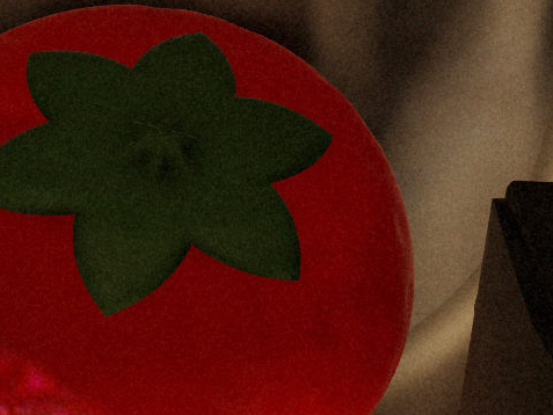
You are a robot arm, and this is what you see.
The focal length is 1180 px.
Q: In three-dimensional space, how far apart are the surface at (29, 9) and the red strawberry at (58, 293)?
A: approximately 3.8 centimetres
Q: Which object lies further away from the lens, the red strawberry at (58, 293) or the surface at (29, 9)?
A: the surface at (29, 9)
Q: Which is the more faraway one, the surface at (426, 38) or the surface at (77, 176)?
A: the surface at (426, 38)
